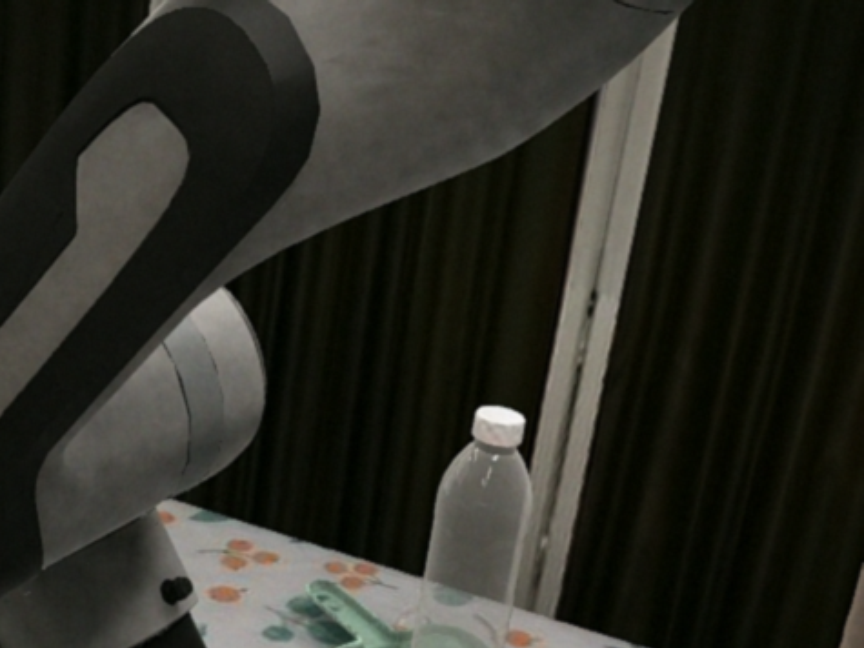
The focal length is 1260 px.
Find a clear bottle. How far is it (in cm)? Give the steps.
Location: (481, 534)
Edge pixels: (429, 544), (521, 560)
Span in the image = sqrt((521 - 429)^2 + (560 - 544)^2) = 93 px
True span ≈ 5.6 cm
Distance from the camera = focal length * true span / span in the image = 1260 * 5.6 / 93 = 75.9 cm
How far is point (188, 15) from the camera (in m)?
0.32
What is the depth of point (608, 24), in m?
0.32
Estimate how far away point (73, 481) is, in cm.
42.2
